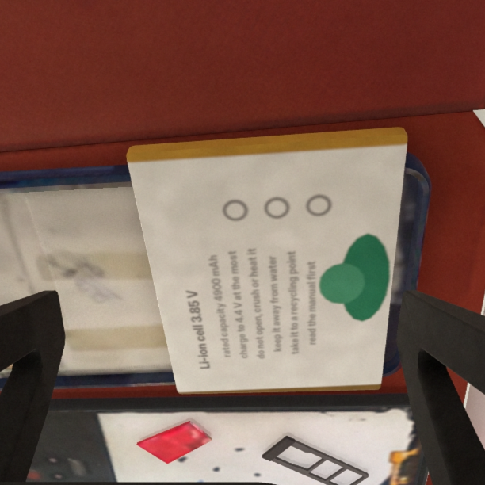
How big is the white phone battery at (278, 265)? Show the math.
True size ≈ 6.3 cm
Edge pixels: (152, 274), (394, 257)
Size in the image = √((394 - 152)² + (274 - 257)²) = 243 px
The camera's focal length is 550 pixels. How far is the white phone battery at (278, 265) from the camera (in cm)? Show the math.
Depth = focal length · true size / size in the image = 550 · 6.3 / 243 = 14.3 cm
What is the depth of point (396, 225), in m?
0.134
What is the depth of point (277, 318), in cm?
15.3
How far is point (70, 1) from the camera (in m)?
0.119
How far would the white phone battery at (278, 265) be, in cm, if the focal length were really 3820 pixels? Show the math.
Depth = focal length · true size / size in the image = 3820 · 6.3 / 243 = 99.0 cm
